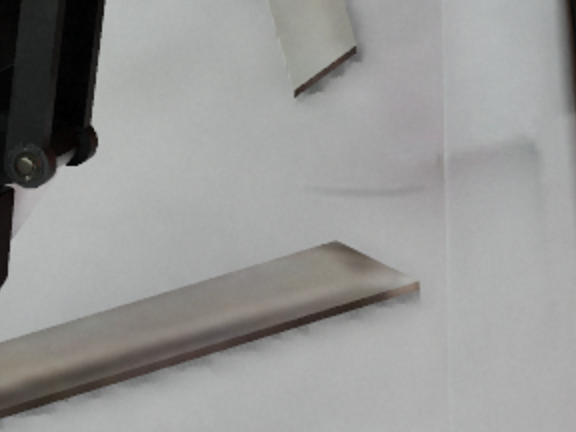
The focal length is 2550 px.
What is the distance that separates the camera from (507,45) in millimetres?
572

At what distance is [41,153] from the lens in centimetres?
38.5

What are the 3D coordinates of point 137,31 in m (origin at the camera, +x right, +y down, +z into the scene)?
(-0.034, -0.042, 0.582)

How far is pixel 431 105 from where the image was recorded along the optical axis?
0.55 meters

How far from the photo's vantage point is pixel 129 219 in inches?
20.37

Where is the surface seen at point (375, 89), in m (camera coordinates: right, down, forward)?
(0.019, -0.028, 0.558)

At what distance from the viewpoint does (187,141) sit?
54.2cm

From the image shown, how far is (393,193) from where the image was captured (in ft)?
1.72

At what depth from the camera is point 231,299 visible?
48.9 centimetres

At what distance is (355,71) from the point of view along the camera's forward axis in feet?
1.85

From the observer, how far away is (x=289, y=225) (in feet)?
1.69
